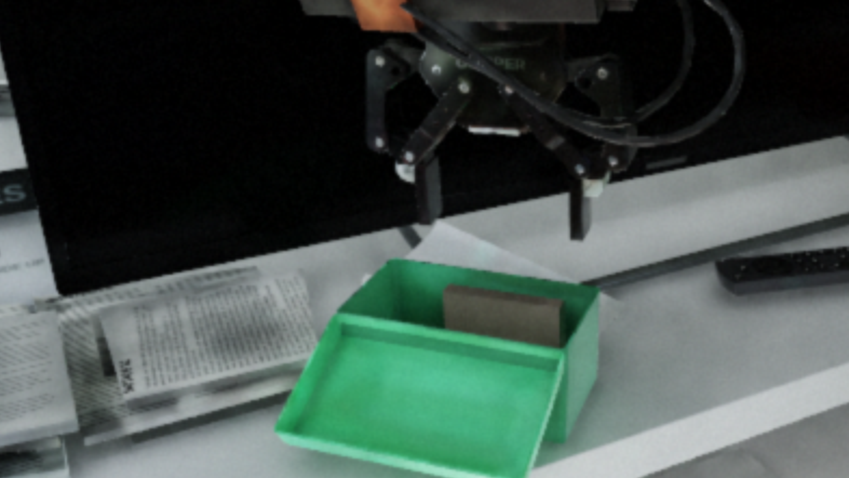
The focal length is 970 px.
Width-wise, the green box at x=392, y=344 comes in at 16 cm.
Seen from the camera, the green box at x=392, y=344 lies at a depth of 56 cm.
